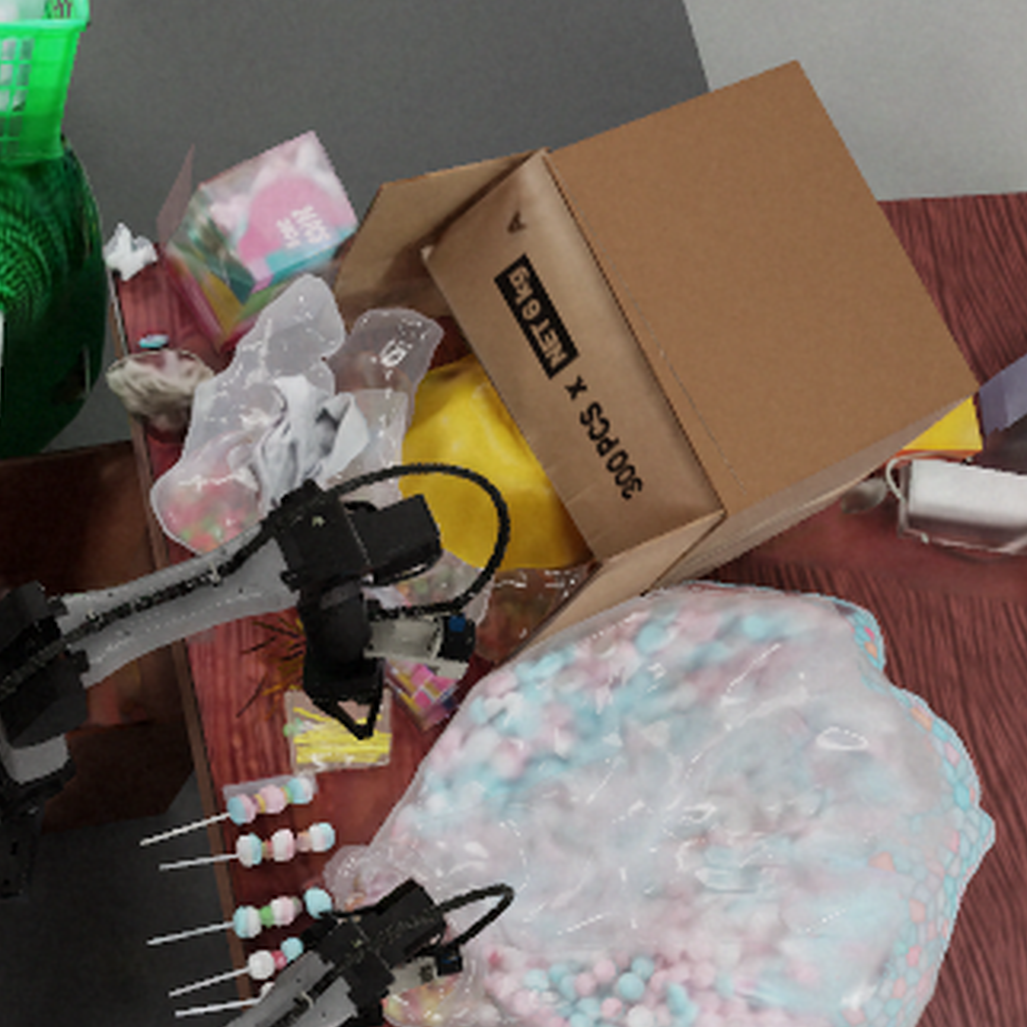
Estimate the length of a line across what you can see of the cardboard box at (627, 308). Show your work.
Actual size ≈ 46.6 cm
Edges: (555, 151), (741, 554)
Size in pixels = sqrt((741 - 555)^2 + (554 - 151)^2) = 444 px
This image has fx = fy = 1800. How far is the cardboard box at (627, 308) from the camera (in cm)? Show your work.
Distance from the camera = focal length * actual size / size in pixels = 1800 * 46.6 / 444 = 188.9 cm
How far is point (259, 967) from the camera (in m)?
1.748
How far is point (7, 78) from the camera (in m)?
2.048
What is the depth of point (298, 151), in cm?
185.1
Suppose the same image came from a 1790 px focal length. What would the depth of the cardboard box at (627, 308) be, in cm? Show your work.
Distance from the camera = focal length * actual size / size in pixels = 1790 * 46.6 / 444 = 187.9 cm
